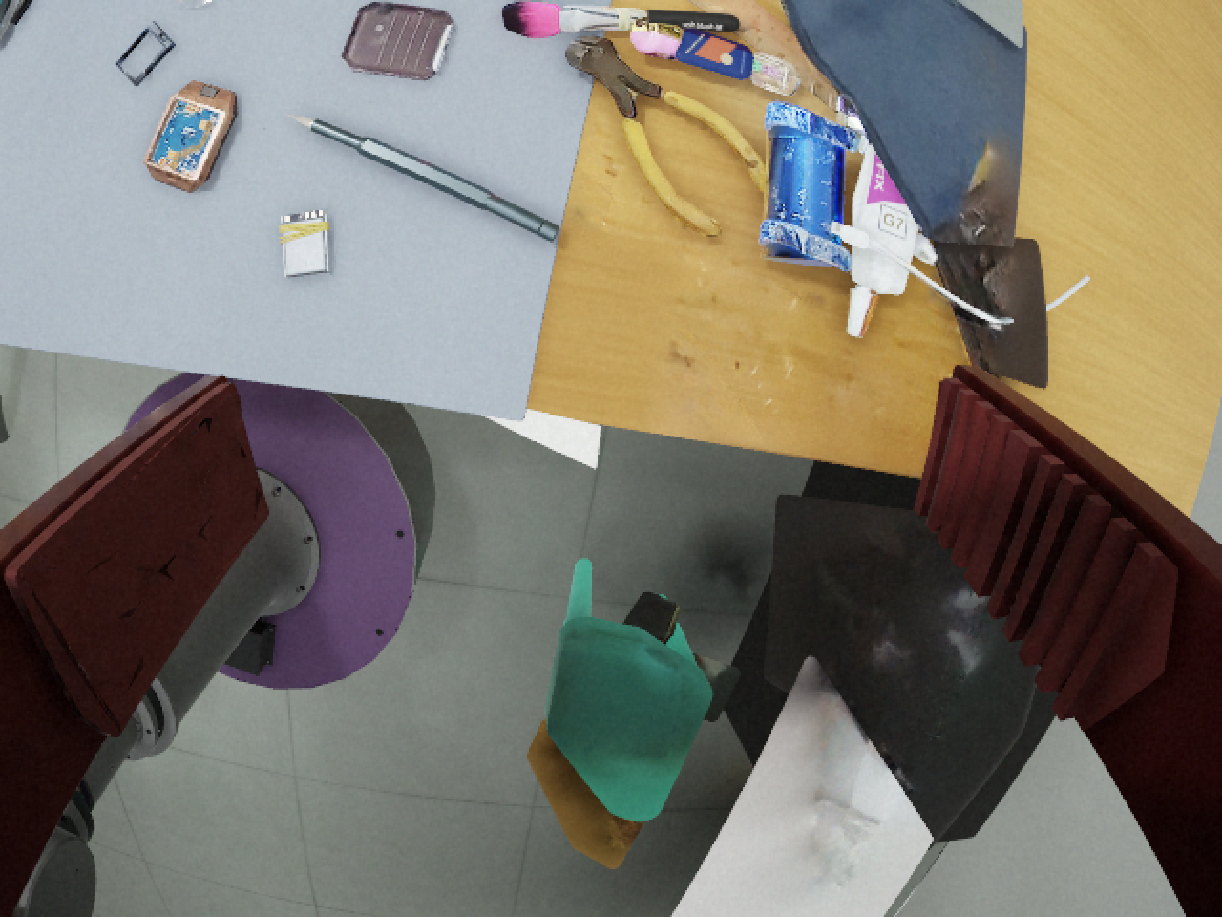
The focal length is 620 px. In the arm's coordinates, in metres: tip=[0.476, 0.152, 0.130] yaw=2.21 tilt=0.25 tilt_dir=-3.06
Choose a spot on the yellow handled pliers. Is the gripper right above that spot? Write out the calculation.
Yellow handled pliers: pixel (581, 50)
Spot straight below the gripper: (533, 332)
Error right in the image ≈ 0.023 m
Error up in the image ≈ 0.139 m
Image right, in the arm's axes = (cos(yaw), sin(yaw)) = (cos(2.21), sin(2.21)) = (-0.597, 0.803)
Image up, in the arm's axes = (-sin(yaw), cos(yaw)) = (-0.803, -0.597)
Move = error right · image right + error up · image up = 0.023 · (-0.597, 0.803) + 0.139 · (-0.803, -0.597) = (-0.125, -0.065) m
New position = tip + move = (0.476, 0.152) + (-0.125, -0.065) = (0.351, 0.087) m
Distance to move = √((-0.125)² + (-0.065)²) = 0.141 m
Lined up (within 0.02 m)? 0.141 ≥ 0.02, so no
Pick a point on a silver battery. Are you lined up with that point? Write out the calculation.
Silver battery: pixel (300, 255)
Spot straight below the gripper: (533, 332)
Error right in the image ≈ -0.112 m
Error up in the image ≈ 0.045 m
Image right, in the arm's axes = (cos(yaw), sin(yaw)) = (cos(2.21), sin(2.21)) = (-0.597, 0.803)
Image up, in the arm's axes = (-sin(yaw), cos(yaw)) = (-0.803, -0.597)
Move = error right · image right + error up · image up = -0.112 · (-0.597, 0.803) + 0.045 · (-0.803, -0.597) = (0.031, -0.117) m
New position = tip + move = (0.476, 0.152) + (0.031, -0.117) = (0.507, 0.035) m
Distance to move = √(0.031² + (-0.117)²) = 0.121 m
Lined up (within 0.02 m)? 0.121 ≥ 0.02, so no
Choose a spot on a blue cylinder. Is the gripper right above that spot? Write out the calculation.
Blue cylinder: pixel (797, 203)
Spot straight below the gripper: (533, 332)
Error right in the image ≈ 0.123 m
Error up in the image ≈ 0.063 m
Image right, in the arm's axes = (cos(yaw), sin(yaw)) = (cos(2.21), sin(2.21)) = (-0.597, 0.803)
Image up, in the arm's axes = (-sin(yaw), cos(yaw)) = (-0.803, -0.597)
Move = error right · image right + error up · image up = 0.123 · (-0.597, 0.803) + 0.063 · (-0.803, -0.597) = (-0.124, 0.061) m
New position = tip + move = (0.476, 0.152) + (-0.124, 0.061) = (0.352, 0.213) m
Distance to move = √((-0.124)² + 0.061²) = 0.138 m
Lined up (within 0.02 m)? 0.138 ≥ 0.02, so no
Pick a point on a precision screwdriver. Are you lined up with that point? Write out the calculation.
Precision screwdriver: pixel (468, 193)
Spot straight below the gripper: (533, 332)
Error right in the image ≈ -0.029 m
Error up in the image ≈ 0.066 m
Image right, in the arm's axes = (cos(yaw), sin(yaw)) = (cos(2.21), sin(2.21)) = (-0.597, 0.803)
Image up, in the arm's axes = (-sin(yaw), cos(yaw)) = (-0.803, -0.597)
Move = error right · image right + error up · image up = -0.029 · (-0.597, 0.803) + 0.066 · (-0.803, -0.597) = (-0.036, -0.063) m
New position = tip + move = (0.476, 0.152) + (-0.036, -0.063) = (0.440, 0.089) m
Distance to move = √((-0.036)² + (-0.063)²) = 0.073 m
Lined up (within 0.02 m)? 0.073 ≥ 0.02, so no
